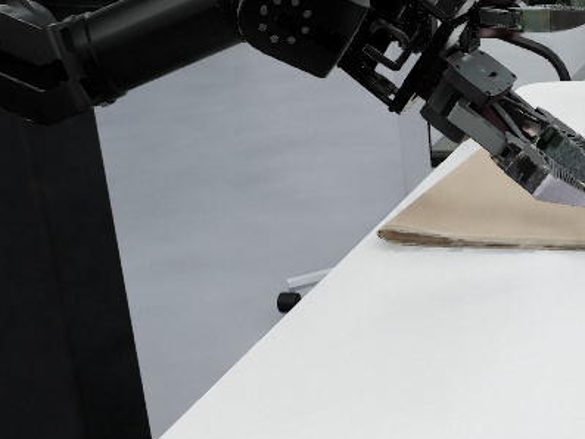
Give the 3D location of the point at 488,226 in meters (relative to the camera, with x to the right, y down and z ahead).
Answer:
(0.184, 0.006, 1.271)

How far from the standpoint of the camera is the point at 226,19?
3.852 ft

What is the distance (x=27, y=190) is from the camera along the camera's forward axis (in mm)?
1518

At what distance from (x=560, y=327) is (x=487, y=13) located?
0.614m

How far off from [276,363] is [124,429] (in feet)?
2.252

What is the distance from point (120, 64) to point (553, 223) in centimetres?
41.8

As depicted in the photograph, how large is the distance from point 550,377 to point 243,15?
1.316 ft

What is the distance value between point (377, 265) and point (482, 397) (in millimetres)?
313

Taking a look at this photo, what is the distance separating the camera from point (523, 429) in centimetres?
87.3

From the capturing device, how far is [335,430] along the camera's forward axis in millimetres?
908

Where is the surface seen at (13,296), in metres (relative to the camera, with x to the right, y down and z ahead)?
(-0.317, 0.089, 1.572)

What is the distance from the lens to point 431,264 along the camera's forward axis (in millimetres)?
1212

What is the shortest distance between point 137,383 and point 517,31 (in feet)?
2.090

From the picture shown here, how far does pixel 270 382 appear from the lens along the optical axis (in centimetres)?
100.2

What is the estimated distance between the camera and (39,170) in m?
1.517

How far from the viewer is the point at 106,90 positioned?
121.1 centimetres

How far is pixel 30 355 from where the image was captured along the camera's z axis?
1590 mm

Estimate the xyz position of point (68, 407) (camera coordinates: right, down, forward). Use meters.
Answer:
(-0.260, 0.218, 1.592)
